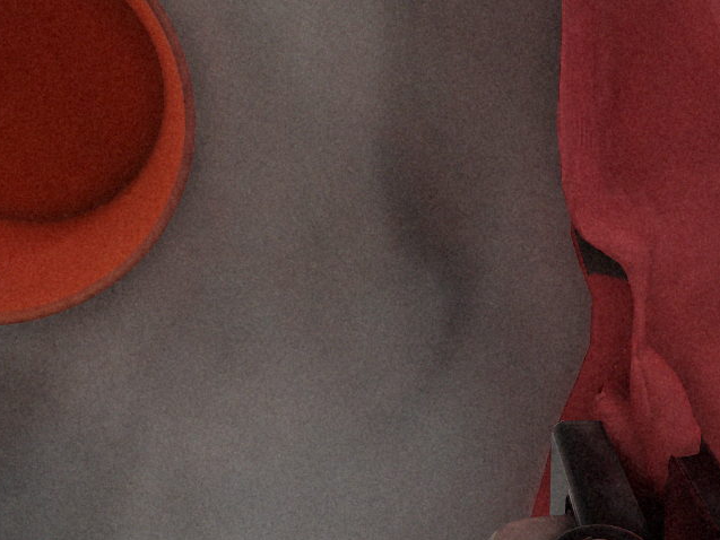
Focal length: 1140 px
Quick one: the spot at pixel [54, 412] or the spot at pixel [570, 64], which is farther out from the camera?

spot at pixel [54, 412]

Quick one: the spot at pixel [430, 86] or the spot at pixel [655, 359], which is farther out from the camera?

spot at pixel [430, 86]

Quick one: the spot at pixel [123, 273] or the spot at pixel [231, 113], which is farther out from the camera?

spot at pixel [231, 113]

How far off is the spot at pixel [54, 412] from the spot at pixel [659, 51]? [inches] Number only.

4.8

Is the spot at pixel [659, 51] more distant from the camera than 10 in? Return a boolean.

false

Using depth, how far is the spot at pixel [430, 86] from the spot at pixel [231, 113]? [inches] Number only.

1.4

